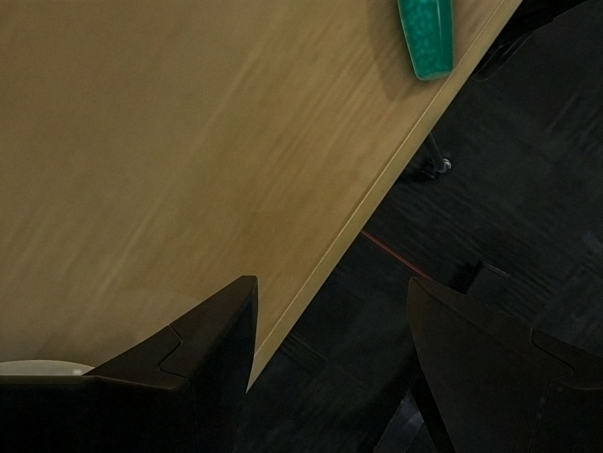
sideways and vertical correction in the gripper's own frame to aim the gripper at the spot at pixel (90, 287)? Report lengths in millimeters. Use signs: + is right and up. [-117, -49]
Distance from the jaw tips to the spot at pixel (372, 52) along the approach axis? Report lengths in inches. 4.6
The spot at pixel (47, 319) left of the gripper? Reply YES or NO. YES
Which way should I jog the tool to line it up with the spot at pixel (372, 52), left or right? right
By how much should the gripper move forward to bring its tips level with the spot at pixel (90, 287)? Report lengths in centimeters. 9.8
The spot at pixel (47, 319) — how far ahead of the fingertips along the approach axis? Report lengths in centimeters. 9.6
